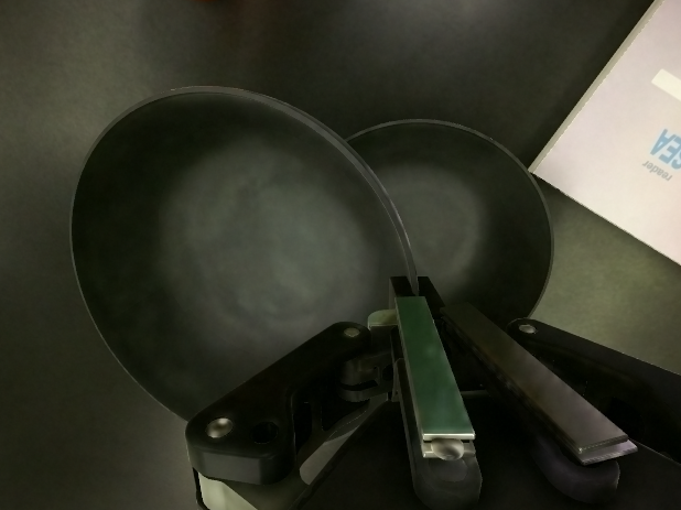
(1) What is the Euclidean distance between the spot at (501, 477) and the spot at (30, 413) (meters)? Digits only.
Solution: 0.551
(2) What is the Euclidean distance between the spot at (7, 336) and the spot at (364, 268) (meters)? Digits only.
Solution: 0.423
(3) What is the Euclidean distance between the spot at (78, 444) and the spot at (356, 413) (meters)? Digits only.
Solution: 0.479
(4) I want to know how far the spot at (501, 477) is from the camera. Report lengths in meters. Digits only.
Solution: 0.074
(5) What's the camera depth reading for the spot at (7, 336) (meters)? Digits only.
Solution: 0.417
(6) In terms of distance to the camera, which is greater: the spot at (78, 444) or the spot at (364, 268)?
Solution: spot at (78, 444)
